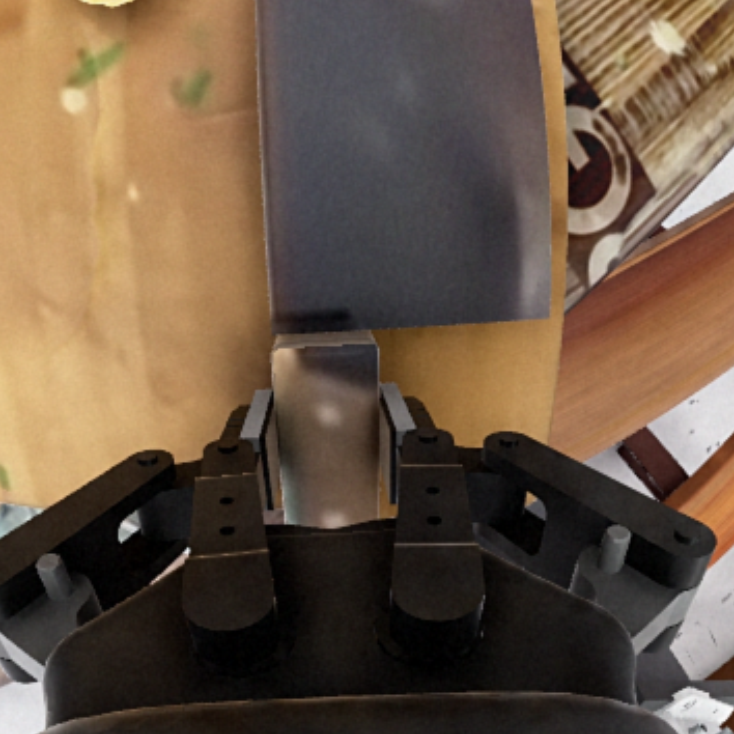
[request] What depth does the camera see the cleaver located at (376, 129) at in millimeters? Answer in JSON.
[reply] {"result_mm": 126}
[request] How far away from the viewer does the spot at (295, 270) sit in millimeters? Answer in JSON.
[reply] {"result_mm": 135}
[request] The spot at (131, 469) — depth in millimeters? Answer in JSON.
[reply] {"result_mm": 101}
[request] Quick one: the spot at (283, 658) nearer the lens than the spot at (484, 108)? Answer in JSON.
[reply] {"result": true}
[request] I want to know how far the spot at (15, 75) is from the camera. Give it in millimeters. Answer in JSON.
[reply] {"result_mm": 126}
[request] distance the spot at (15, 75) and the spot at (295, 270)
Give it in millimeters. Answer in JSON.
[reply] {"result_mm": 133}
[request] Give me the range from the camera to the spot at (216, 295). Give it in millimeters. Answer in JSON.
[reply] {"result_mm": 160}
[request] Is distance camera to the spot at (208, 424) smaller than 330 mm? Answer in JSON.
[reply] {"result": true}
